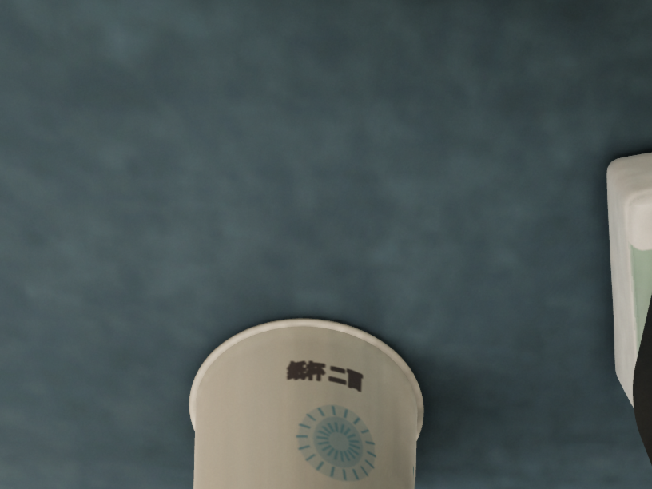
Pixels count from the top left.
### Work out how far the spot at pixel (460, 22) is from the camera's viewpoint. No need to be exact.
Close to 23 cm.

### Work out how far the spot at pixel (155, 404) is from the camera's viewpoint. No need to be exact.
Close to 29 cm.

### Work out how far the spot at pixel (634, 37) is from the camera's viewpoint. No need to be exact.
Close to 23 cm.

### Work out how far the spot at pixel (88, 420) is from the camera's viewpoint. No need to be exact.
Close to 30 cm.

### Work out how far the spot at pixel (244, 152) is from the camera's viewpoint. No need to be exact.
Close to 25 cm.

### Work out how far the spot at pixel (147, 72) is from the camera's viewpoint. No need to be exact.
Close to 23 cm.

